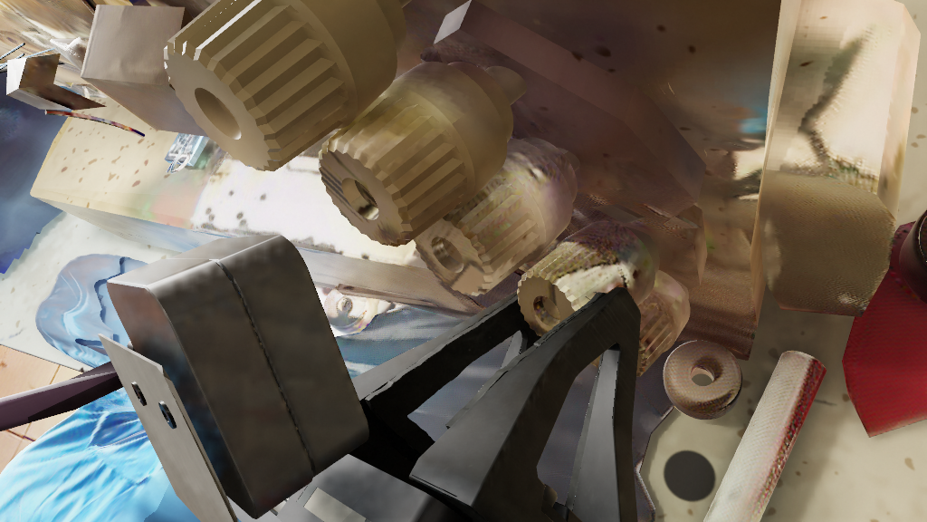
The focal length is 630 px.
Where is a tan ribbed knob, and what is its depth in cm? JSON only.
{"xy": [398, 151], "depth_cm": 11.8}
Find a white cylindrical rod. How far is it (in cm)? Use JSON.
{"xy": [780, 428], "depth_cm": 31.1}
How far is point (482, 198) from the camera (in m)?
0.143
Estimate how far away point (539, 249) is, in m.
0.153
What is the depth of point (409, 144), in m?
0.119
